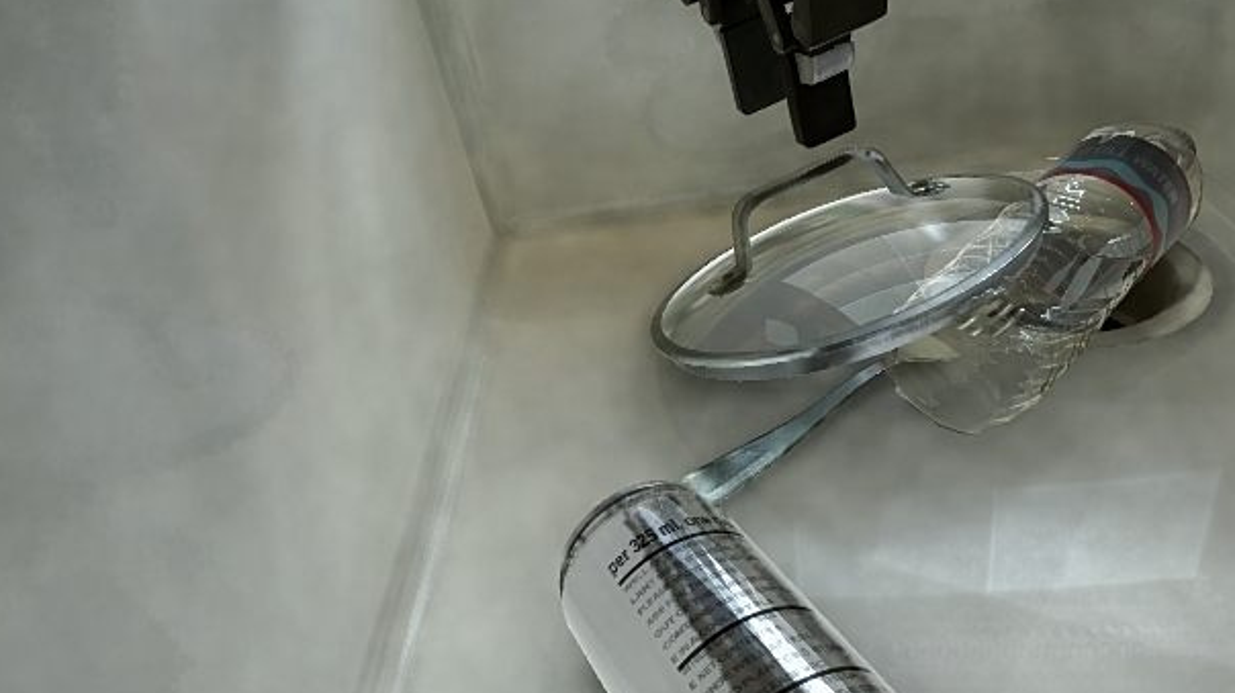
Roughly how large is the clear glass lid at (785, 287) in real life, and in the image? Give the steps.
Real size: about 16.8 cm
Edges: (656, 348), (1018, 178)
Size in pixels = sqrt((1018 - 656)^2 + (348 - 178)^2) = 400 px
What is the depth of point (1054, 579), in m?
0.26
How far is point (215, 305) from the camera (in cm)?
22.5
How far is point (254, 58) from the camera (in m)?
0.27
